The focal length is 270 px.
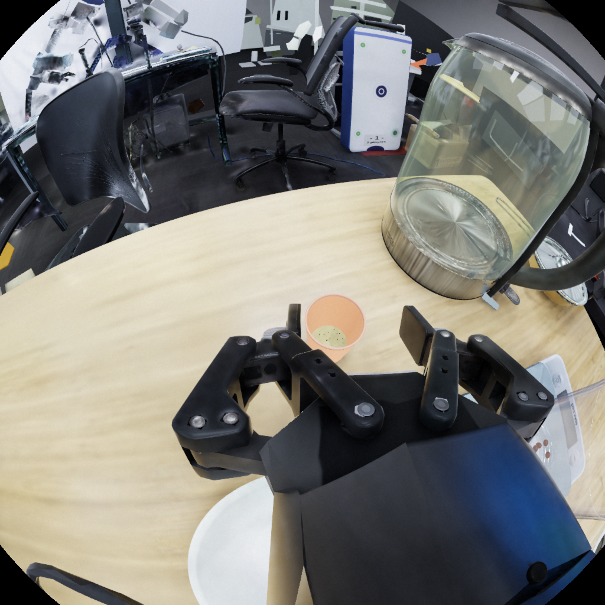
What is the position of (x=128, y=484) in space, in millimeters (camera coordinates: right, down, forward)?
(-144, 150, 151)

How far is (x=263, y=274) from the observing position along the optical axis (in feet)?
0.826

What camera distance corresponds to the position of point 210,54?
0.827m

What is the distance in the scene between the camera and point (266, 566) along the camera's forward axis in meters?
0.126

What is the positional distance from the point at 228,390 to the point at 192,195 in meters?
1.626

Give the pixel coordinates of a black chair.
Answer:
(100,154)

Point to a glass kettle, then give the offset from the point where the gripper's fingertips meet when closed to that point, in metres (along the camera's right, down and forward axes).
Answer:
(513, 145), offset (0.099, -0.105, -0.063)

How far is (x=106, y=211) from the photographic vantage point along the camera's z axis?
38.7 centimetres

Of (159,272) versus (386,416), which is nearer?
(386,416)

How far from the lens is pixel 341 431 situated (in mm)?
71

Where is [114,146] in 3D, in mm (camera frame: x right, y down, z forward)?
(-422, -349, 422)

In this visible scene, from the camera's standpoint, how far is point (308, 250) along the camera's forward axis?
0.877 feet

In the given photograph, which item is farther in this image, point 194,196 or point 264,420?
point 194,196

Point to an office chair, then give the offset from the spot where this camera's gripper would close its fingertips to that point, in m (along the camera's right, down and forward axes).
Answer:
(283, 109), offset (-0.117, -0.869, 0.804)

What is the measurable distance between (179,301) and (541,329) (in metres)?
0.405

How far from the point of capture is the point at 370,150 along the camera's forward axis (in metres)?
1.717

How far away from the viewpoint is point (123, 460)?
16.1 cm

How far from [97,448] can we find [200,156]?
6.550 ft

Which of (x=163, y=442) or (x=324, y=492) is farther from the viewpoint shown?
(x=163, y=442)

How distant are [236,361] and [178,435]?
3.9 cm
